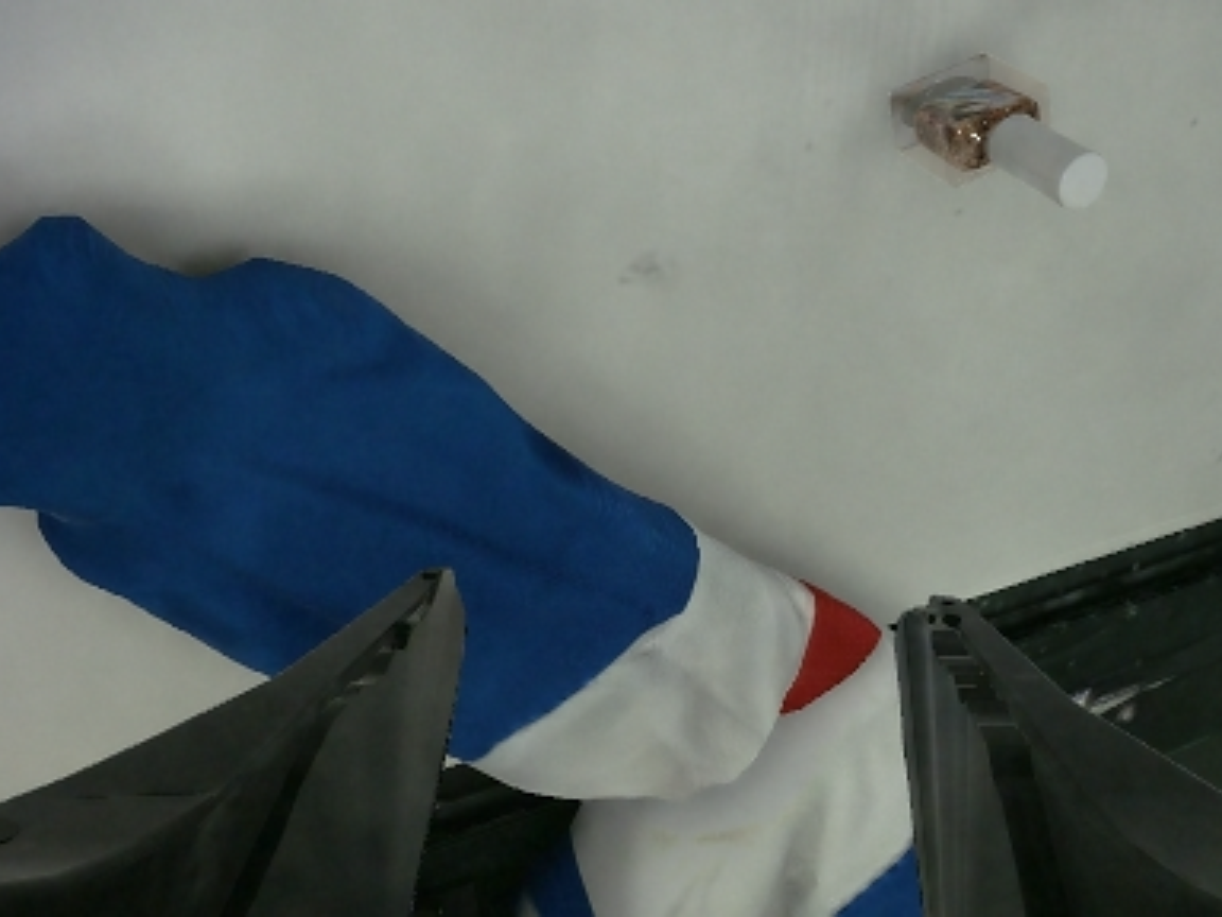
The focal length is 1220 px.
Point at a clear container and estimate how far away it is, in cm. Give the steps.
Pixel: (953, 97)
Opposite edges: (896, 149), (1050, 87)
Size in pixels = √((1050 - 896)² + (149 - 87)²) = 166 px
Real size ≈ 4.6 cm
Depth = focal length × real size / size in pixels = 1220 × 4.6 / 166 = 33.8 cm
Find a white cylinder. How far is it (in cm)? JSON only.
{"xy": [1074, 176], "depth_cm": 30.5}
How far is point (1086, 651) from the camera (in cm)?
54.6
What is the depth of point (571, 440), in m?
0.361
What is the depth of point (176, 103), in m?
0.266
